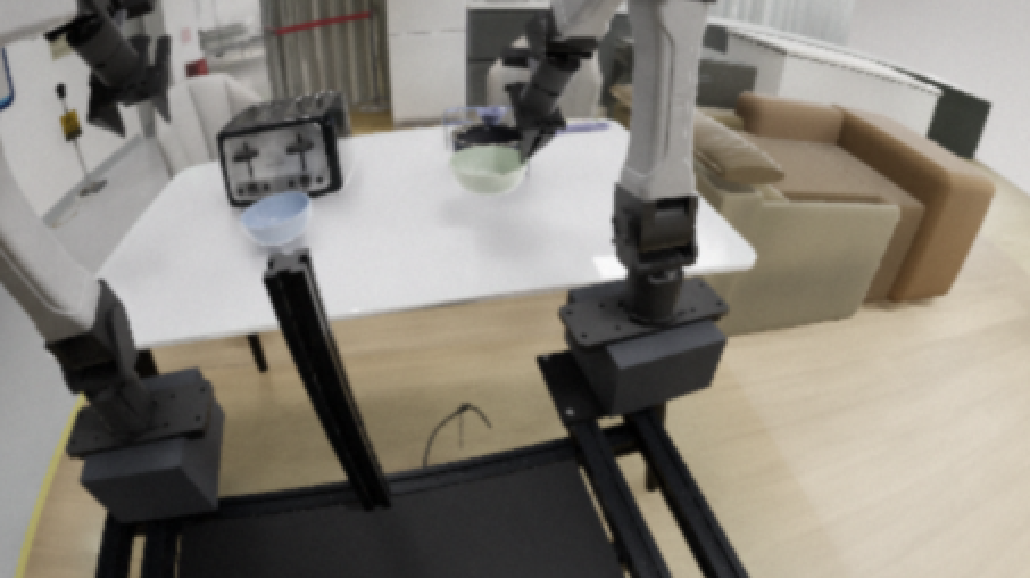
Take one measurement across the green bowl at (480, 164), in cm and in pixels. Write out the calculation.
Actual size ≈ 12.1 cm
Edges: (450, 170), (526, 170)
Size in pixels = 526 - 450 = 76 px
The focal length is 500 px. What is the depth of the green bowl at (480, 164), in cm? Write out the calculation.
Depth = focal length * actual size / size in pixels = 500 * 12.1 / 76 = 79.6 cm
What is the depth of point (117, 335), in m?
0.33
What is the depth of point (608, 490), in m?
0.49
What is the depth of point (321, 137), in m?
0.82
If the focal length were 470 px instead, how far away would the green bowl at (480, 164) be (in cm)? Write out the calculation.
Depth = focal length * actual size / size in pixels = 470 * 12.1 / 76 = 74.8 cm
